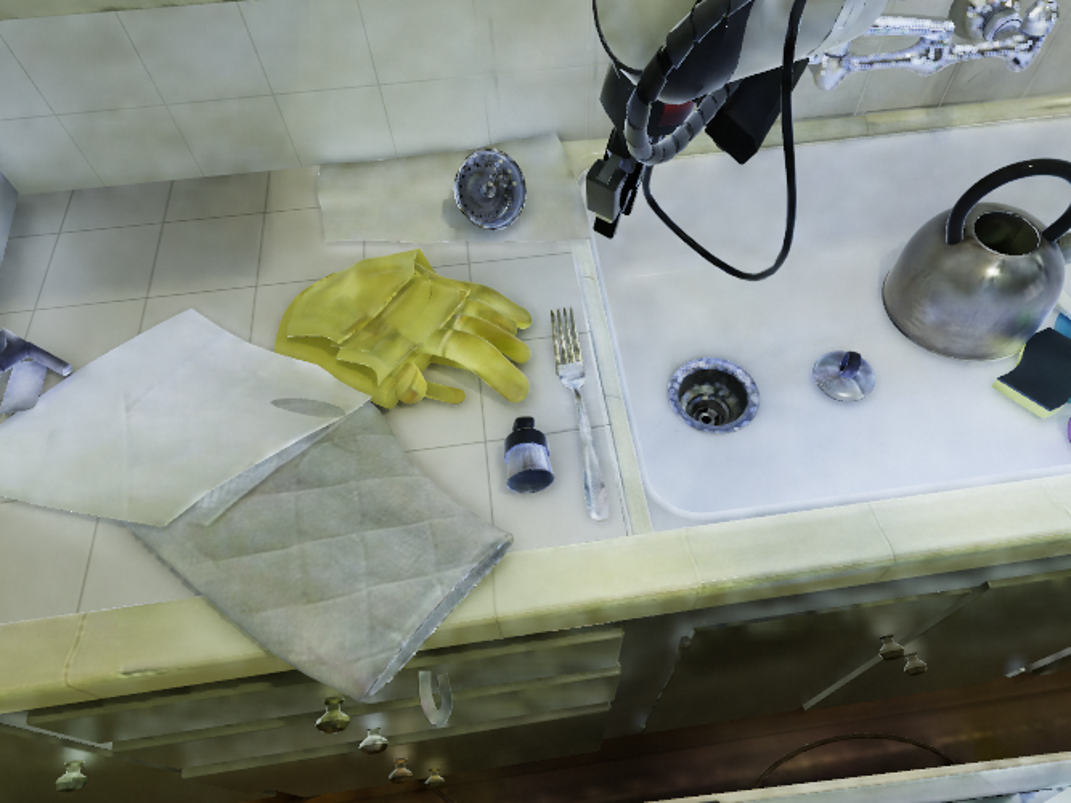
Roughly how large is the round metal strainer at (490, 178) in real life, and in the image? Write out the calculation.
Physical size ≈ 8.2 cm
Edges: (490, 147), (490, 229)
Apparent size = 229 - 147 = 82 px
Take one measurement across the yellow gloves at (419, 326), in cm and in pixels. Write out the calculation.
Physical size ≈ 13.7 cm
Edges: (380, 404), (444, 277)
Apparent size = √((444 - 380)² + (404 - 277)²) = 142 px
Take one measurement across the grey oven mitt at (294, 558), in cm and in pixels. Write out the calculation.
Physical size ≈ 18.4 cm
Edges: (235, 623), (401, 445)
Apparent size = √((401 - 235)² + (623 - 445)²) = 243 px
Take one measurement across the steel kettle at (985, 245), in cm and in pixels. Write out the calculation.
Physical size ≈ 17.0 cm
Edges: (943, 210), (1056, 304)
Apparent size = √((1056 - 943)² + (304 - 210)²) = 147 px
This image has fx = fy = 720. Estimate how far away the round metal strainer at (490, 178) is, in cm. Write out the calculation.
Distance from the camera = focal length · physical size / apparent size = 720 · 8.2 / 82 = 72.0 cm
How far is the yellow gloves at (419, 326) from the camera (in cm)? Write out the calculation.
Distance from the camera = focal length · physical size / apparent size = 720 · 13.7 / 142 = 69.5 cm
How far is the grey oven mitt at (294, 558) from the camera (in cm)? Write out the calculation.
Distance from the camera = focal length · physical size / apparent size = 720 · 18.4 / 243 = 54.5 cm
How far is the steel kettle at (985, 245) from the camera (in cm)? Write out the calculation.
Distance from the camera = focal length · physical size / apparent size = 720 · 17.0 / 147 = 83.3 cm
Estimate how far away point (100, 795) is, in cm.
96.8
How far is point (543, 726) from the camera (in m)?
0.898
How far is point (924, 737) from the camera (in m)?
1.358
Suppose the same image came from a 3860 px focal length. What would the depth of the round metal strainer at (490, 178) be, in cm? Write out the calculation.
Distance from the camera = focal length · physical size / apparent size = 3860 · 8.2 / 82 = 386.0 cm
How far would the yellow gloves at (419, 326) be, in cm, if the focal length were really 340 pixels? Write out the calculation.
Distance from the camera = focal length · physical size / apparent size = 340 · 13.7 / 142 = 32.8 cm
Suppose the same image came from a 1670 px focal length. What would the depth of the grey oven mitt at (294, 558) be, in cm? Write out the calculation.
Distance from the camera = focal length · physical size / apparent size = 1670 · 18.4 / 243 = 126.5 cm
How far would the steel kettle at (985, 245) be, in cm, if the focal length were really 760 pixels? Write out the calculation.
Distance from the camera = focal length · physical size / apparent size = 760 · 17.0 / 147 = 87.9 cm
